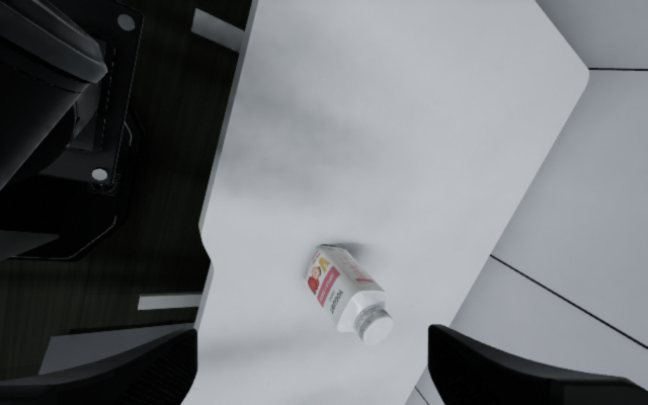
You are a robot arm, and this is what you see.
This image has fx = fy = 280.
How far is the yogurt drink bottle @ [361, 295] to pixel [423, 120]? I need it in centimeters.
It comes to 23.6 cm.
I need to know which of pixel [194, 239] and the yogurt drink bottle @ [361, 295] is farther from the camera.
Pixel [194, 239] is farther.
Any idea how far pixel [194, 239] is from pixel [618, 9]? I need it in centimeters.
I get 119.2 cm.
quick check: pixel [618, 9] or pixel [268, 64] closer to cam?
Pretty sure it's pixel [268, 64].
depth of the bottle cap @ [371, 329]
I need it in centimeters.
I'd estimate 28.9 cm.
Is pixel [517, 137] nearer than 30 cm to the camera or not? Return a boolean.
False
